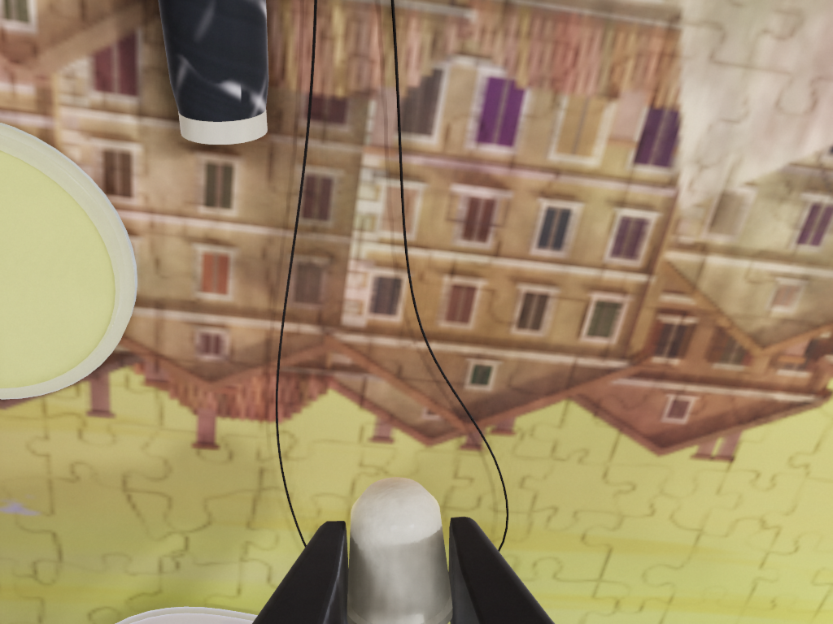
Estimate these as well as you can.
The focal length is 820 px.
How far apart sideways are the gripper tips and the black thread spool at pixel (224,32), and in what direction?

left 0.8 inches

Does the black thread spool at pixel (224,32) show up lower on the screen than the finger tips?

no

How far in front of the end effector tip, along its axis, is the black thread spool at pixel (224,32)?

0.7 inches

